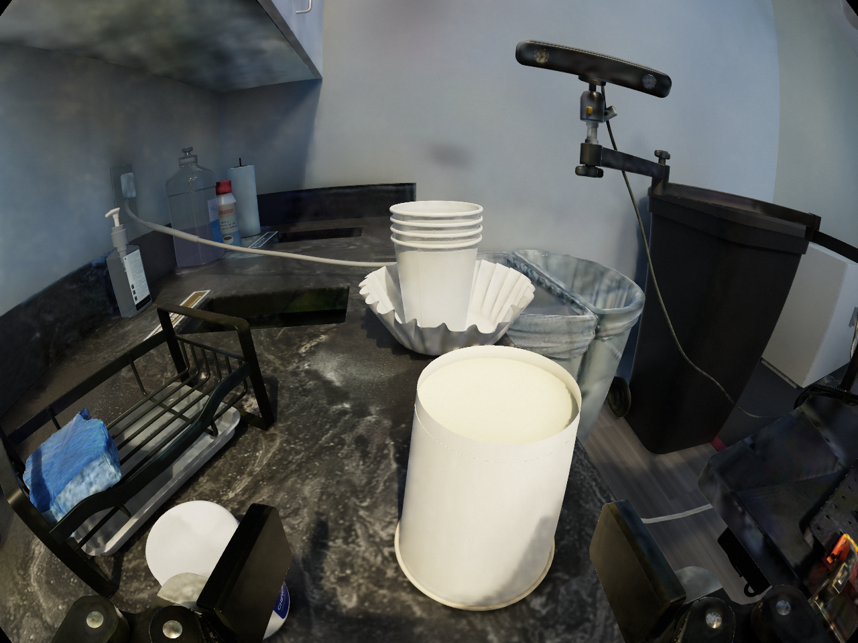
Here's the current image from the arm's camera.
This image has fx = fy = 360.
gripper pushed 20 cm where it points... still short of the black sponge holder at (208, 409)? Write 1 for yes and 0 for no.
0
gripper pushed 10 cm where it points... still short of the spot at (362, 519)? Write 1 for yes and 0 for no.
0
gripper pushed 20 cm where it points... still short of the spot at (260, 401)? Write 1 for yes and 0 for no.
0
gripper pushed 6 cm where it points... still short of the spot at (423, 469)? Write 1 for yes and 0 for no.
0
TCP to the blue cloth at (52, 467), side/vertical/depth components? No need to be exact. Answer in a sentence.
That's 21 cm left, 3 cm down and 1 cm forward.
